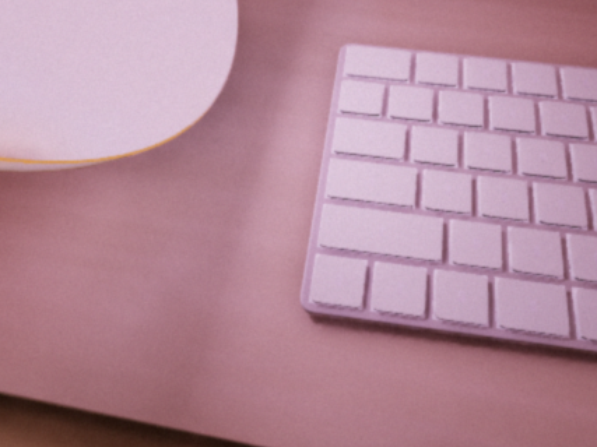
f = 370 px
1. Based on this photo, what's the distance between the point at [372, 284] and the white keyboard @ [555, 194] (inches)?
2.8 in
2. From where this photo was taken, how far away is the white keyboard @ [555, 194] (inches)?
4.8 in
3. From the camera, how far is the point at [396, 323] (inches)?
4.2 in
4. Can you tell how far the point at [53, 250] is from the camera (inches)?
5.0 in
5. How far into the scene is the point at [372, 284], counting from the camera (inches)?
4.4 in
